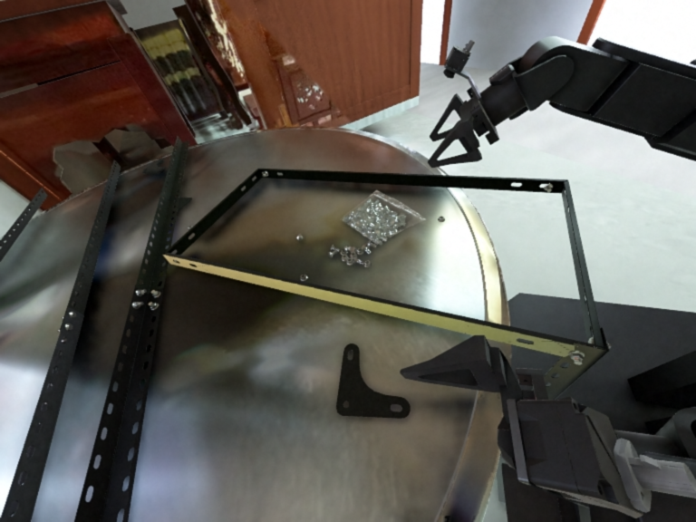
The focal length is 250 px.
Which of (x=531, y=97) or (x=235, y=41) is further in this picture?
(x=235, y=41)

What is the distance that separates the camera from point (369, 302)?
12.06 inches

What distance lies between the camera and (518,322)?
755mm

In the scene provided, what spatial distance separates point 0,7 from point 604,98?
6.888ft

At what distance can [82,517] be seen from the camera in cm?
21.3

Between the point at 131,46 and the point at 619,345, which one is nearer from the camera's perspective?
the point at 619,345

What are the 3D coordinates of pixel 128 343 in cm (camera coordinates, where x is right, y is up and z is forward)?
(-29.5, -11.0, 33.1)

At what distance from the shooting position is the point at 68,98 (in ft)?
4.264

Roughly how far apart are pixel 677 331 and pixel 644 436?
929mm

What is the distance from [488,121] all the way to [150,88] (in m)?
1.914

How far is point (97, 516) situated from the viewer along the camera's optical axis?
0.733ft

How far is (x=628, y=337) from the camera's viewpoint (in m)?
0.680

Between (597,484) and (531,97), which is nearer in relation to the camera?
(597,484)

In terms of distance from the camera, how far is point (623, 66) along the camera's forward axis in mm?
308

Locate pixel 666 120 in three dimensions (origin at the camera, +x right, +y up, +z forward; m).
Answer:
(0.429, 0.190, 0.332)

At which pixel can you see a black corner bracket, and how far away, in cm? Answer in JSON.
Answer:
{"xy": [347, 390], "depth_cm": 26.2}

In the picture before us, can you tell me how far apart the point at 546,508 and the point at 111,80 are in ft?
7.085

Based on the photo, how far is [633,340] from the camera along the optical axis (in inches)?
26.52
